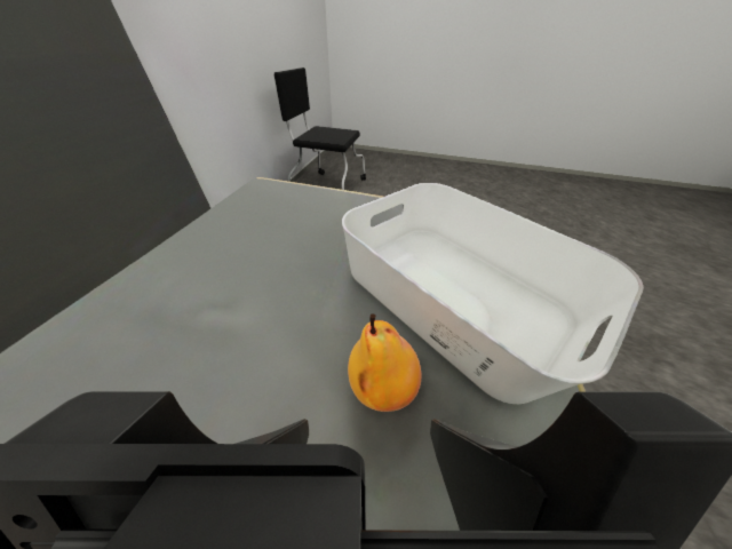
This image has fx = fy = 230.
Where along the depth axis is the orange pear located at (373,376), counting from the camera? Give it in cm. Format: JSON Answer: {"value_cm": 19.3}
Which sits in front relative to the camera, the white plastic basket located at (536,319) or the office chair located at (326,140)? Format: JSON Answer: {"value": "white plastic basket"}
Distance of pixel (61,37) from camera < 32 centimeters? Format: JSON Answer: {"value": false}
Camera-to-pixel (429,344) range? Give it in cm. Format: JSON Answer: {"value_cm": 28.0}
